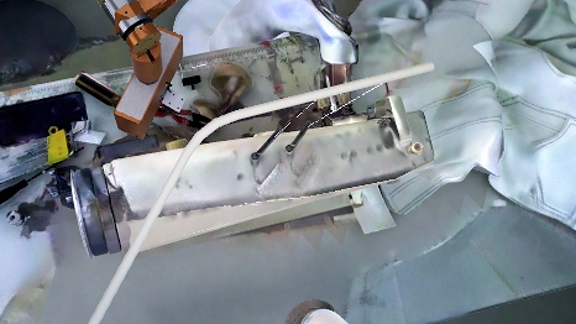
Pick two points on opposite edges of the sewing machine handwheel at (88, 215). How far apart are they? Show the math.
Actual size ≈ 12.4 cm
Endpoints: (78, 169), (97, 255)
Size in the image = sqrt((97 - 78)^2 + (255 - 169)^2) = 88 px
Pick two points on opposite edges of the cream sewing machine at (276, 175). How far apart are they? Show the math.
Actual size ≈ 19.1 cm
Endpoints: (262, 116), (288, 221)
Size in the image = sqrt((288 - 262)^2 + (221 - 116)^2) = 108 px
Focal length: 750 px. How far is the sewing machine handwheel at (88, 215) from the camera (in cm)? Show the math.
Distance = focal length * actual size / size in the image = 750 * 12.4 / 88 = 105.7 cm
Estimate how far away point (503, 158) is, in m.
1.330
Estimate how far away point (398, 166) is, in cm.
108.7
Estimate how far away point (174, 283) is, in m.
1.287
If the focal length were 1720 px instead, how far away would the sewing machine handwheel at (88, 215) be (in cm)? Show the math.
Distance = focal length * actual size / size in the image = 1720 * 12.4 / 88 = 242.4 cm
